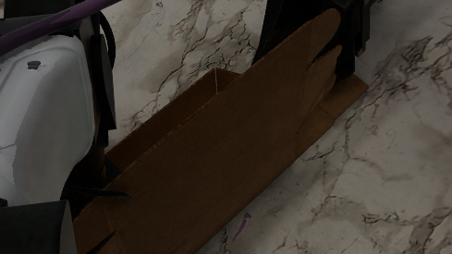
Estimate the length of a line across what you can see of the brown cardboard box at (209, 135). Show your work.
Physical size ≈ 10.5 cm
Edges: (178, 96), (258, 195)
Size in the image = √((258 − 178)² + (195 − 96)²) = 127 px
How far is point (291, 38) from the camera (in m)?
0.494
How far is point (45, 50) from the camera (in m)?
0.314
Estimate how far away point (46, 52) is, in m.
0.314
